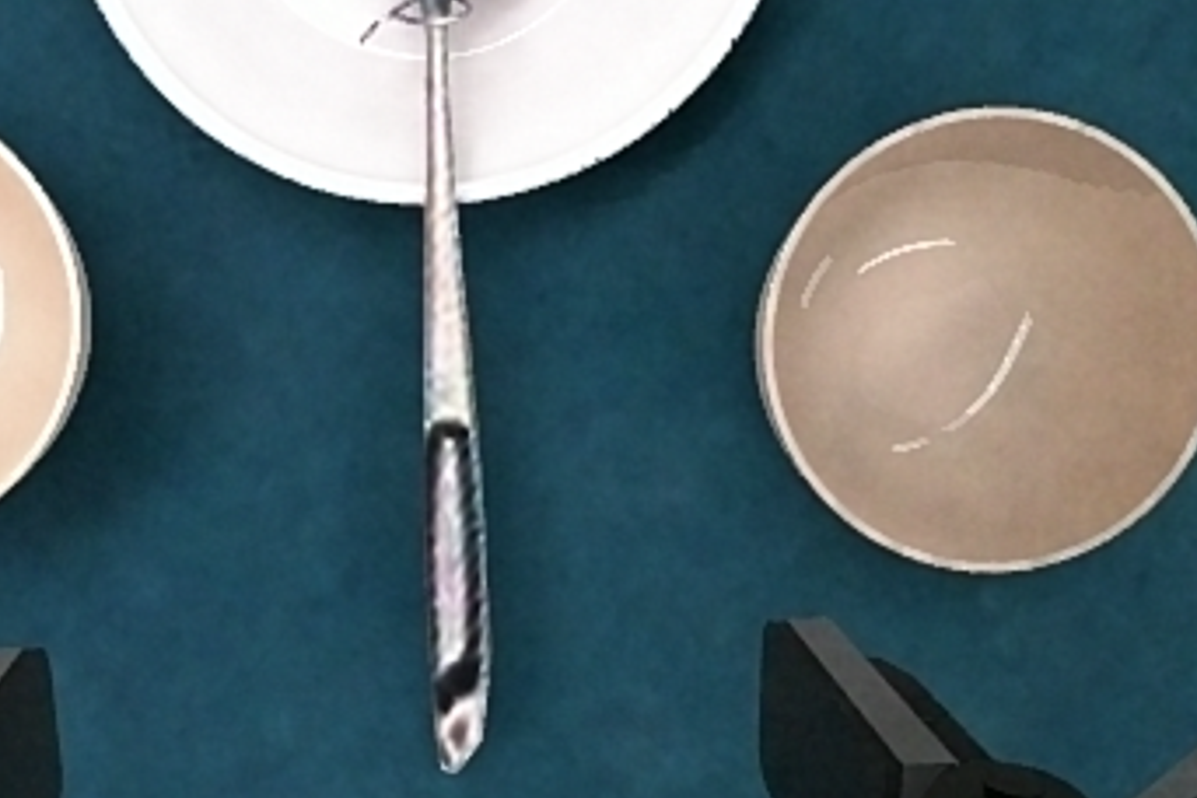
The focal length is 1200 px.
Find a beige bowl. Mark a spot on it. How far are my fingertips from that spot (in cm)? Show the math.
Where the fingertips would meet: at (410, 684), depth ≈ 15.1 cm
Beige bowl: at (1009, 386), depth ≈ 35.7 cm
Forward = object depth − fingertip depth = 35.7 − 15.1 = 20.6 cm
Right of the fingertips ≈ 17.4 cm
Down from the fingertips ≈ -4.3 cm
Straight-line distance = √(forward² + right² + down²) = √(20.6² + 17.4² + (-4.3)²) = 27.3 cm
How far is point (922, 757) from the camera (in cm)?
10.8
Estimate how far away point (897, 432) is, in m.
0.360
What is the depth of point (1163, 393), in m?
0.318
